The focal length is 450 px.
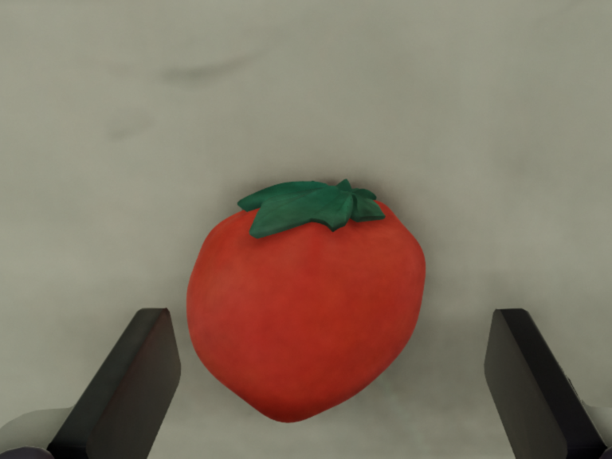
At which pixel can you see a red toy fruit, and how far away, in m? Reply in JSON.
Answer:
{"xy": [270, 285], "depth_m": 0.083}

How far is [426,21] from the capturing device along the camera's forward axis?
10.5 centimetres

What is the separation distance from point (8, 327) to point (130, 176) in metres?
0.071

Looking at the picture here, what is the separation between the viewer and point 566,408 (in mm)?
72

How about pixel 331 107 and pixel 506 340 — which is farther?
pixel 331 107

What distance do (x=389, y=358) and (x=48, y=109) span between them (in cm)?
10.4

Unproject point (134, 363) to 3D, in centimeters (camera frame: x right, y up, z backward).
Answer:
(-3.3, -2.6, -8.9)

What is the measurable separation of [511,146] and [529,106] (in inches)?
0.43

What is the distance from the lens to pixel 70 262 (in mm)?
140

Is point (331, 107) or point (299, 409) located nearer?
point (299, 409)

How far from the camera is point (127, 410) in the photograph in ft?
0.283

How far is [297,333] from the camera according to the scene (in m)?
0.083

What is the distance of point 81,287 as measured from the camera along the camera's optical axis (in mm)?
144

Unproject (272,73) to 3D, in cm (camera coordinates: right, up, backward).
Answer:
(-0.8, 3.9, -11.2)

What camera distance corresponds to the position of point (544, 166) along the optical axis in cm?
11.9

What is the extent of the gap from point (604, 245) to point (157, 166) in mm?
132

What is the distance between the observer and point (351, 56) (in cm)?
10.9
